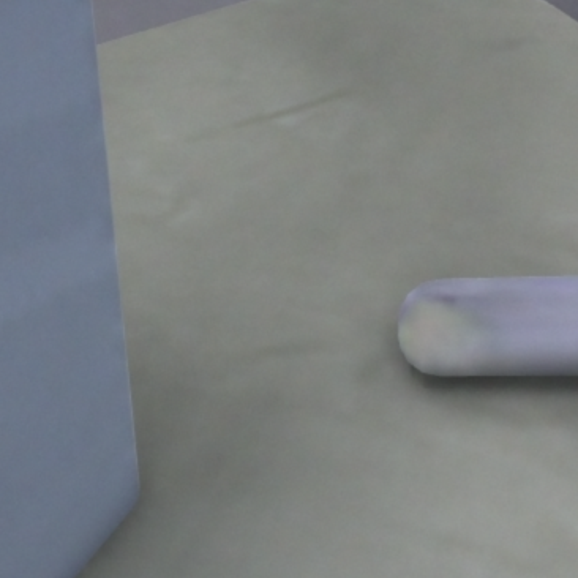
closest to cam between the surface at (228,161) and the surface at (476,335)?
surface at (476,335)
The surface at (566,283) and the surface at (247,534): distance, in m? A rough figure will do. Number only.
0.17
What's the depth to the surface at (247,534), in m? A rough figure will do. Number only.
0.49
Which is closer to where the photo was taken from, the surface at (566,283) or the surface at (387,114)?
surface at (566,283)
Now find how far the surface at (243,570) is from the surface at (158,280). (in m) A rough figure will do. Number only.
0.18
